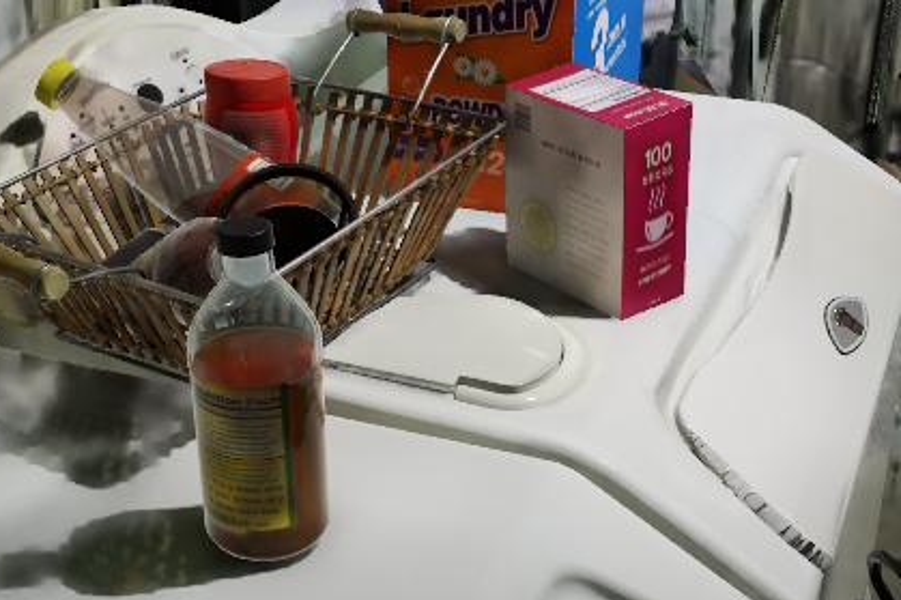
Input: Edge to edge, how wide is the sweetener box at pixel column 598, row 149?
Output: 0.135 metres.
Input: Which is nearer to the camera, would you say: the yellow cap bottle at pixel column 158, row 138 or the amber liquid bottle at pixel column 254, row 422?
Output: The amber liquid bottle.
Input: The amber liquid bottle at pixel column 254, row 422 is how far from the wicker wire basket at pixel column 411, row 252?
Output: 0.310 metres.
